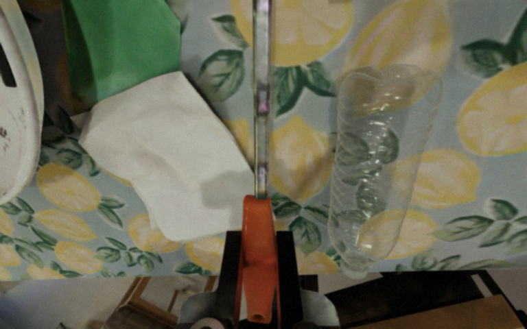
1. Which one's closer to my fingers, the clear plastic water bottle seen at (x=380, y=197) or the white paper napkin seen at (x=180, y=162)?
The clear plastic water bottle
